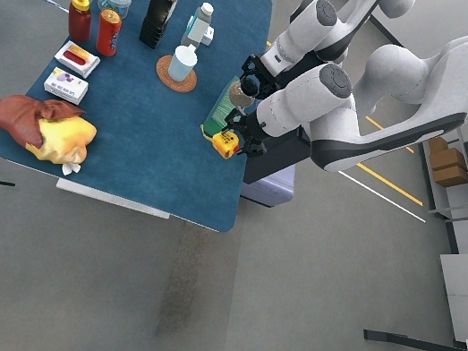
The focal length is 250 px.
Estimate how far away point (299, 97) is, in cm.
46.1
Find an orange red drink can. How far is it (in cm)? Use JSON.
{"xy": [111, 26], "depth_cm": 72.8}
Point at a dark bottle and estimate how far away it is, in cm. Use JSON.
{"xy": [151, 34], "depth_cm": 88.2}
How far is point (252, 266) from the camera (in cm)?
171.5
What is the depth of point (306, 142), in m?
0.946
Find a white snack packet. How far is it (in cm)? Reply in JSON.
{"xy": [73, 55], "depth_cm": 75.1}
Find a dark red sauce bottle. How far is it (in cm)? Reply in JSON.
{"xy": [82, 28], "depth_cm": 75.5}
